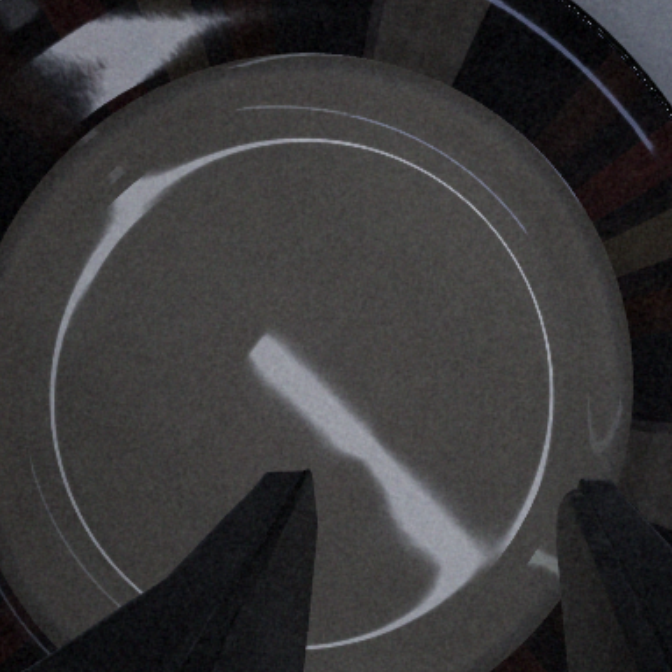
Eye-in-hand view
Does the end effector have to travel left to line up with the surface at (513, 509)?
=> No.
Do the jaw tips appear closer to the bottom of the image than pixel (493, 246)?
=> Yes.
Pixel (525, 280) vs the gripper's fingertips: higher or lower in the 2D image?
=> In the 2D image, pixel (525, 280) appears higher than the gripper's fingertips.
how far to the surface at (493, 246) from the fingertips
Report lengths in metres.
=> It measures 0.17 metres.
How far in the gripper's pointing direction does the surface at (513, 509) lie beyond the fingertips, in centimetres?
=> About 9 centimetres, forward only.
